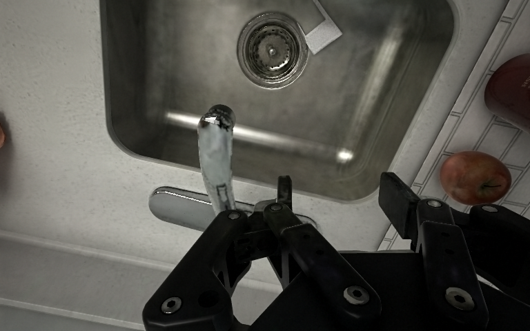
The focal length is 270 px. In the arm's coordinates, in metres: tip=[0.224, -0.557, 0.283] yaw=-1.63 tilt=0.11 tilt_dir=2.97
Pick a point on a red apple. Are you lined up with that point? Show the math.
Red apple: pixel (491, 176)
Spot straight below the gripper: (300, 81)
Error right in the picture ≈ 0.190 m
Error up in the picture ≈ -0.068 m
Picture right, in the arm's axes = (cos(yaw), sin(yaw)) = (cos(-1.63), sin(-1.63)) = (-0.059, -0.998)
Picture up, in the arm's axes = (-sin(yaw), cos(yaw)) = (0.998, -0.059)
Move = error right × picture right + error up × picture up = 0.190 × (-0.059, -0.998) + (-0.068) × (0.998, -0.059) = (-0.079, -0.186) m
Goal = tip + move = (0.224, -0.557) + (-0.079, -0.186) = (0.145, -0.743) m
Length of the move = √((-0.079)² + (-0.186)²) = 0.202 m
Lined up (within 0.02 m)? 0.202 ≥ 0.02, so no
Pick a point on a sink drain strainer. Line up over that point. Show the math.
Sink drain strainer: pixel (271, 56)
Spot straight below the gripper: (300, 81)
Error right in the picture ≈ -0.048 m
Error up in the picture ≈ 0.039 m
Picture right, in the arm's axes = (cos(yaw), sin(yaw)) = (cos(-1.63), sin(-1.63)) = (-0.059, -0.998)
Picture up, in the arm's axes = (-sin(yaw), cos(yaw)) = (0.998, -0.059)
Move = error right × picture right + error up × picture up = -0.048 × (-0.059, -0.998) + 0.039 × (0.998, -0.059) = (0.042, 0.046) m
Goal = tip + move = (0.224, -0.557) + (0.042, 0.046) = (0.266, -0.511) m
Length of the move = √(0.042² + 0.046²) = 0.062 m
Lined up to begin with (within 0.02 m)? 0.062 ≥ 0.02, so no
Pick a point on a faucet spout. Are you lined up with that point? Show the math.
Faucet spout: pixel (216, 174)
Spot straight below the gripper: (300, 81)
Error right in the picture ≈ -0.083 m
Error up in the picture ≈ -0.012 m
Picture right, in the arm's axes = (cos(yaw), sin(yaw)) = (cos(-1.63), sin(-1.63)) = (-0.059, -0.998)
Picture up, in the arm's axes = (-sin(yaw), cos(yaw)) = (0.998, -0.059)
Move = error right × picture right + error up × picture up = -0.083 × (-0.059, -0.998) + (-0.012) × (0.998, -0.059) = (-0.007, 0.084) m
Goal = tip + move = (0.224, -0.557) + (-0.007, 0.084) = (0.217, -0.473) m
Length of the move = √((-0.007)² + 0.084²) = 0.084 m
Lined up (within 0.02 m)? 0.084 ≥ 0.02, so no
